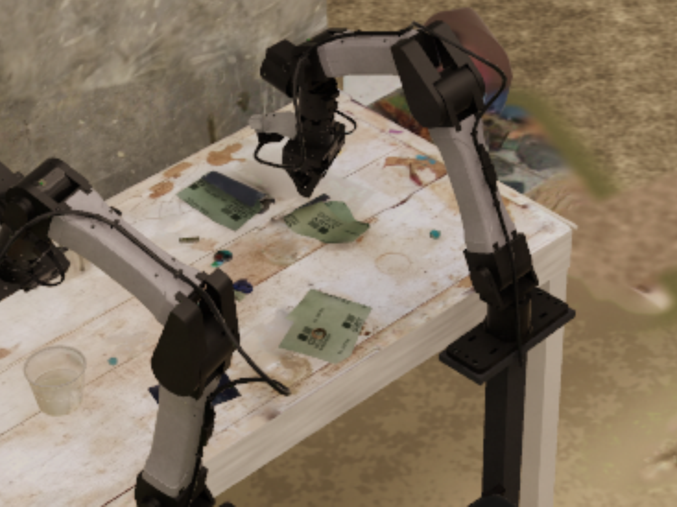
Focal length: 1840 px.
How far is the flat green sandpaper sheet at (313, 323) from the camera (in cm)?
287.3
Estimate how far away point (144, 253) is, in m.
2.070
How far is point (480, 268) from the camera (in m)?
2.592
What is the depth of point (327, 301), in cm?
276.5
